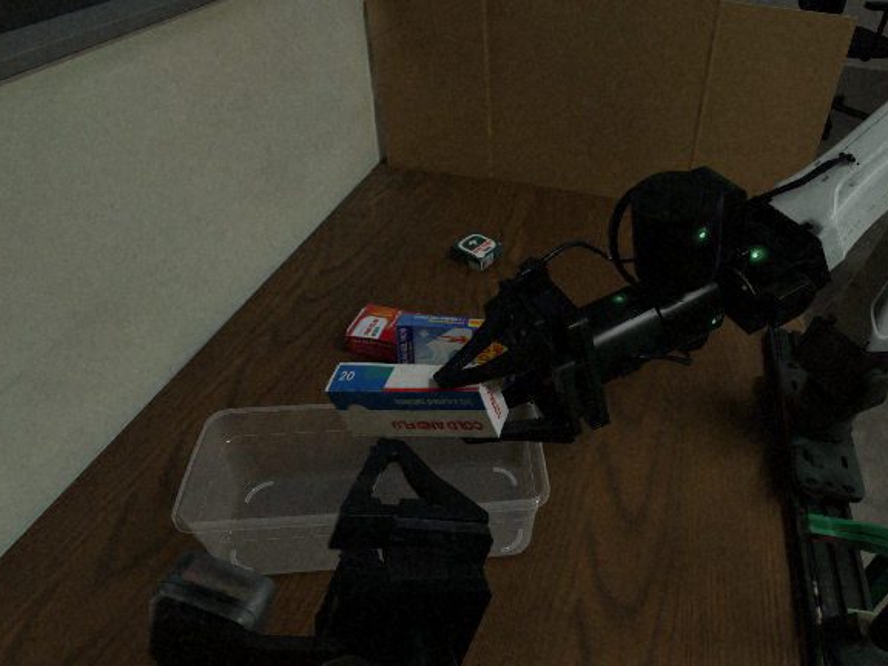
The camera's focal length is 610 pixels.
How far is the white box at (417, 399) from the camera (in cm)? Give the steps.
Physical size: about 12.3 cm
Edges: (330, 398), (503, 401)
Size in pixels = sqrt((503 - 330)^2 + (401 - 398)^2) = 173 px
Distance = focal length * physical size / size in pixels = 610 * 12.3 / 173 = 43.4 cm
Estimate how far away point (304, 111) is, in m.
0.942
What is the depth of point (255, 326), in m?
0.839
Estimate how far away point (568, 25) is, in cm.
102.9
